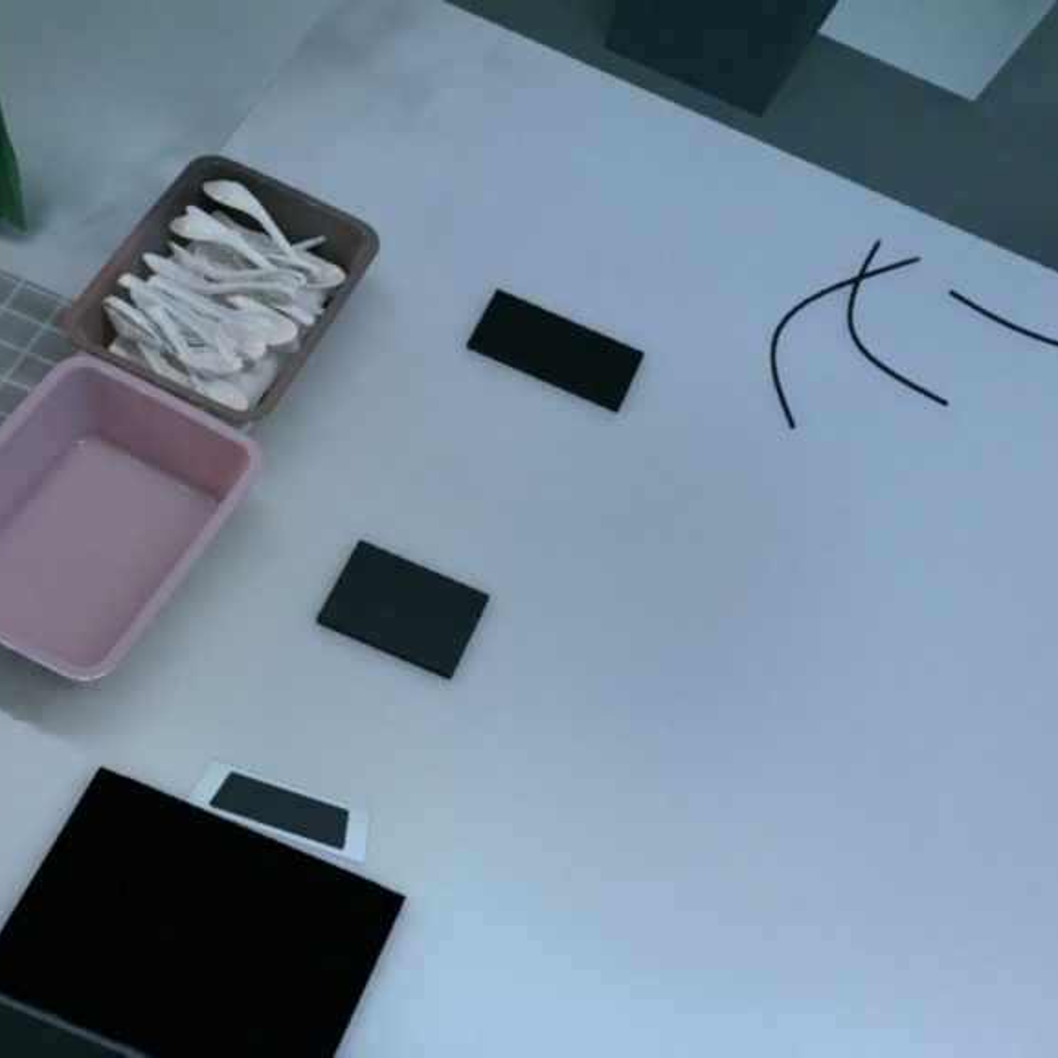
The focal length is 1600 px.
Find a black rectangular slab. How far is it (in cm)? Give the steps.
Location: (546, 357)
Endpoints: (481, 317), (631, 383)
Span in the image = sqrt((631 - 481)**2 + (383 - 317)**2) = 164 px
Physical span ~ 18.9 cm
Depth = focal length * physical span / span in the image = 1600 * 18.9 / 164 = 184.4 cm
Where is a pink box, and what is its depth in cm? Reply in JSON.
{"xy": [61, 522], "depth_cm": 158.9}
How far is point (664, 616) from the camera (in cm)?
171.2
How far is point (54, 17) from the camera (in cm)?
193.1
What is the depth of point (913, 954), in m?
1.584
